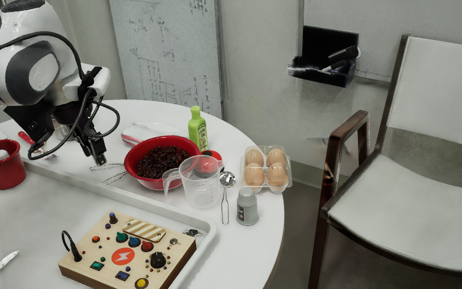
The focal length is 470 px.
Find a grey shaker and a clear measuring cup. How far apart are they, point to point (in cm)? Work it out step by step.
Grey shaker: at (249, 198), depth ~ 88.1 cm
Clear measuring cup: at (196, 177), depth ~ 98.7 cm
Offset across the image ~ 11.1 cm
Depth offset = 98.7 - 88.1 = 10.6 cm
Straight-line distance = sqrt(offset across the image**2 + depth offset**2) = sqrt(11.1**2 + 10.6**2) = 15.3 cm
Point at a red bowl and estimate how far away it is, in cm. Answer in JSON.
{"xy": [193, 149], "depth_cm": 104.6}
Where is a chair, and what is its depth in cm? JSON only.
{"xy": [408, 224], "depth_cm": 136.0}
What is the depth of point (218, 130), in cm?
118.8
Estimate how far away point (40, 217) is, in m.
0.956
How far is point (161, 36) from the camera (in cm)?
208.1
